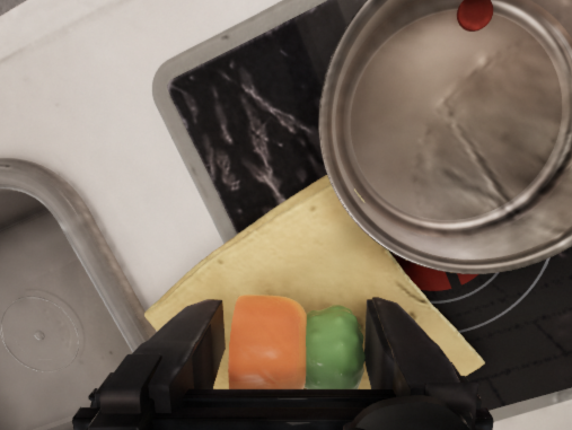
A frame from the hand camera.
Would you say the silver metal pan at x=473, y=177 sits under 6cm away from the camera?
no

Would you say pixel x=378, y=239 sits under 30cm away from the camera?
yes

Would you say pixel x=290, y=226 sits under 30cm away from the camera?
yes

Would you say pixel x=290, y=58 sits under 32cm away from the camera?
yes

